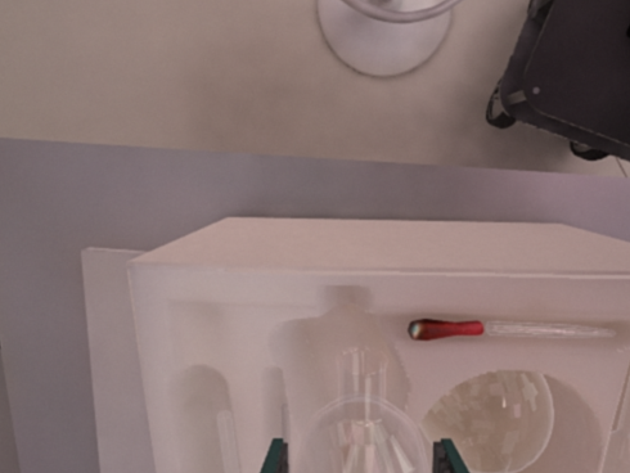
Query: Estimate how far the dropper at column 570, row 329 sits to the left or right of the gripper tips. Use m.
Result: About 0.113 m to the right.
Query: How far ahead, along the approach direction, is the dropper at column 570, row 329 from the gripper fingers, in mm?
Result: I'd say 51 mm.
